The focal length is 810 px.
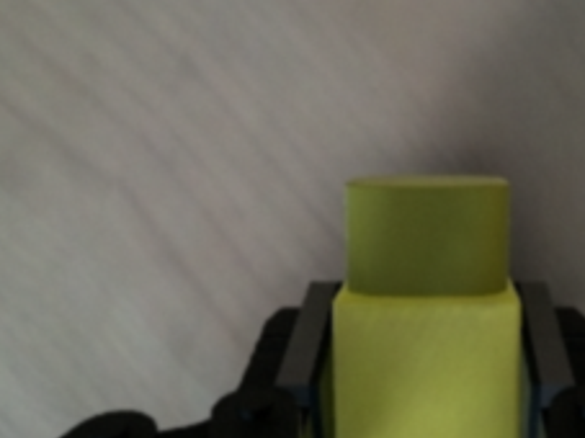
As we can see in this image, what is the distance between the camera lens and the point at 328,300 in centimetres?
14.4

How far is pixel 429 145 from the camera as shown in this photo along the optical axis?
0.163 meters

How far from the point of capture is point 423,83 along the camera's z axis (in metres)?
0.162

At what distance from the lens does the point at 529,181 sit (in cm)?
16.0

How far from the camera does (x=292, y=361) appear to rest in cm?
12.6

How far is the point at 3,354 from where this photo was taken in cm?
18.4

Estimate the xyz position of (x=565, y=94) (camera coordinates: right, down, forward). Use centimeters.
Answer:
(5.5, -2.5, 15.7)

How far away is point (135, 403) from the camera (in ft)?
0.592

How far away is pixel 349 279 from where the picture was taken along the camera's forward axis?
0.137 meters

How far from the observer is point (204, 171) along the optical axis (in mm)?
172
